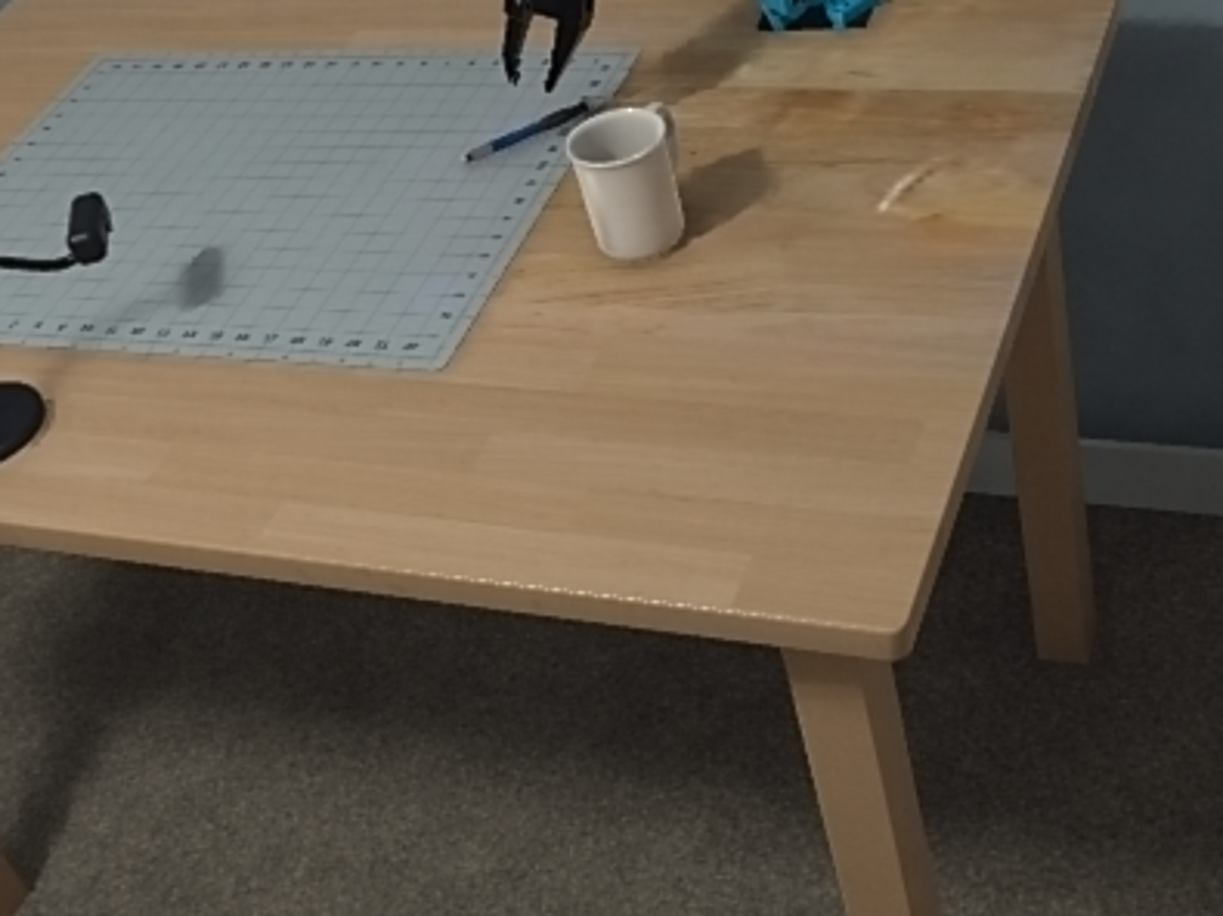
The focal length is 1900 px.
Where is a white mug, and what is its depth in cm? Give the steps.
Pixel: (633, 168)
Edges: (614, 111), (650, 256)
Apparent size = √((650 - 614)² + (256 - 111)²) = 149 px
Actual size ≈ 11.5 cm
Distance = focal length · actual size / apparent size = 1900 · 11.5 / 149 = 146.6 cm
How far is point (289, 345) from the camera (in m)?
1.478
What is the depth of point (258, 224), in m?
1.628
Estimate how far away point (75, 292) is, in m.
1.607
